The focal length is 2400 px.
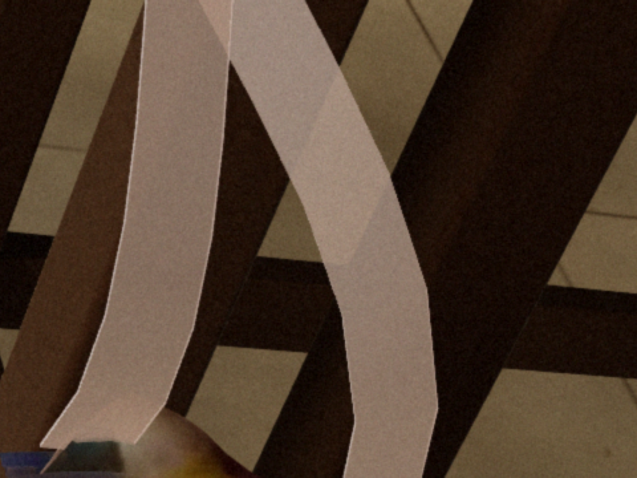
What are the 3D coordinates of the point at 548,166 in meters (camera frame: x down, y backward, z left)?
(-0.020, -0.648, -0.062)

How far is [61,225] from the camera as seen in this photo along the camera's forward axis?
65.2 cm

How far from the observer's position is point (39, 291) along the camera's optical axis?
66.2cm

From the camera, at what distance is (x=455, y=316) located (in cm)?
67.5

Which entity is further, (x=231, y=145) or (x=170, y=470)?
(x=231, y=145)

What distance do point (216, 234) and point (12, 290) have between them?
0.520 meters

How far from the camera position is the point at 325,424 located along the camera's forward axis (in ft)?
2.319

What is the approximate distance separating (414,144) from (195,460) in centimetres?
14.3

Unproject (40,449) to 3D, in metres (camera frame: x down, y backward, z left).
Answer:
(0.057, -0.653, 0.076)

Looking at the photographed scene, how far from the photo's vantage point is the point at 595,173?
0.655 metres

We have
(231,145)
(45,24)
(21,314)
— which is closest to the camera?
(231,145)

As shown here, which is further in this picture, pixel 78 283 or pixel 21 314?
pixel 21 314

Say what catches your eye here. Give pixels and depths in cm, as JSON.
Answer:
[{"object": "translucent pink strips", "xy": [293, 53], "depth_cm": 56.6}]

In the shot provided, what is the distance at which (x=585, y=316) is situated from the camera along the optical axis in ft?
4.130

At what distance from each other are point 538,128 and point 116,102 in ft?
0.367

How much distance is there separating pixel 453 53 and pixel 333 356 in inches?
4.04

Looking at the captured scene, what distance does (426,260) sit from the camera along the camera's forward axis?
0.662m

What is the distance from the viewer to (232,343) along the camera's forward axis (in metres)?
1.193
